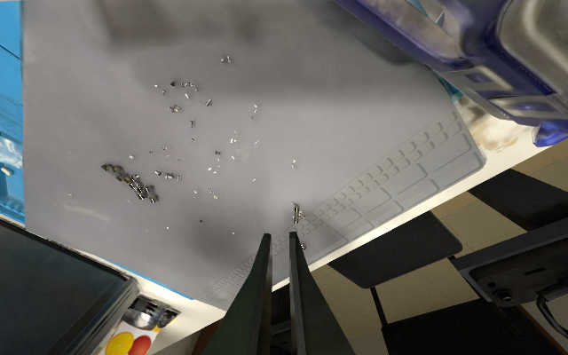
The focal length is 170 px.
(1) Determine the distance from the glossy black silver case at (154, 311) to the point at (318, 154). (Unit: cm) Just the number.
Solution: 41.8
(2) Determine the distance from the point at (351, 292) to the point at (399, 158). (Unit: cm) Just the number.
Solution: 196.9
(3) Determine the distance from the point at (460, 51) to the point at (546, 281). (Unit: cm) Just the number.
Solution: 25.7
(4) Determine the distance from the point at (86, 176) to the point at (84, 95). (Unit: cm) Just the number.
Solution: 8.5
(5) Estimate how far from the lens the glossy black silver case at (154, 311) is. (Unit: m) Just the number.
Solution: 0.312
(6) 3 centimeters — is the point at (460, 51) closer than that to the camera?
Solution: Nope
